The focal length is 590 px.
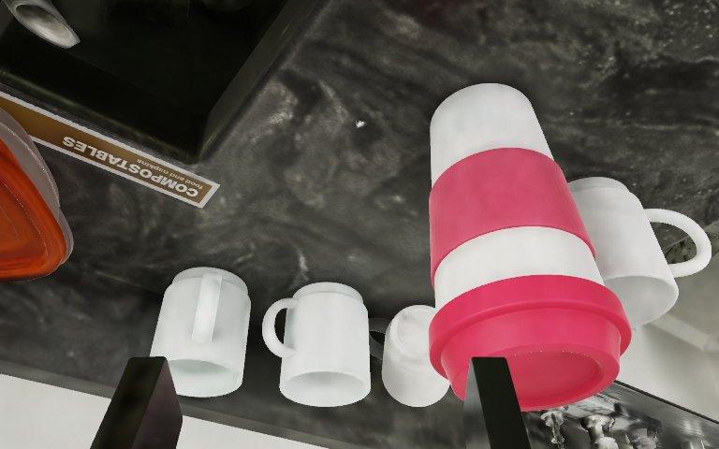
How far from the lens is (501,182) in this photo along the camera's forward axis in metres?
0.301

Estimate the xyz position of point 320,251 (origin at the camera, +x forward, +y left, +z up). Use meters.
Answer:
(0.501, 0.033, -0.023)

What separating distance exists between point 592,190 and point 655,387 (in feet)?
1.588

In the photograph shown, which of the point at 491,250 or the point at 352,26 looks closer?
the point at 491,250

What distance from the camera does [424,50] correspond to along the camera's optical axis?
0.346 meters

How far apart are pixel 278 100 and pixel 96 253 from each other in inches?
9.38

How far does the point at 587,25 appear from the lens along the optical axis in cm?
33.4

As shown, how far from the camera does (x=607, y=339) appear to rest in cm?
25.6

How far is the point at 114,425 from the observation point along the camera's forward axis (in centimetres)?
10.4

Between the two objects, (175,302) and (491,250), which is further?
(175,302)

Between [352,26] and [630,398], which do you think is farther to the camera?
[630,398]

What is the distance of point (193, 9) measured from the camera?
67.5 cm

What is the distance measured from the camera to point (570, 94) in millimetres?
372

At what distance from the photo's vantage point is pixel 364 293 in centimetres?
55.4

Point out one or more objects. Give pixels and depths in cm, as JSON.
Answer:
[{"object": "food tub", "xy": [16, 141], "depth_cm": 33.8}, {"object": "white mug", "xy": [340, 316], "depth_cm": 51.0}, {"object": "small red lid", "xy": [525, 323], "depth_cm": 25.1}]

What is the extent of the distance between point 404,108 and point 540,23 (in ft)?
0.313

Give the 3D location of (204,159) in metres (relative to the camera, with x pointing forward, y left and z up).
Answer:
(0.414, 0.109, 0.046)

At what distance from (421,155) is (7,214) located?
0.277 metres
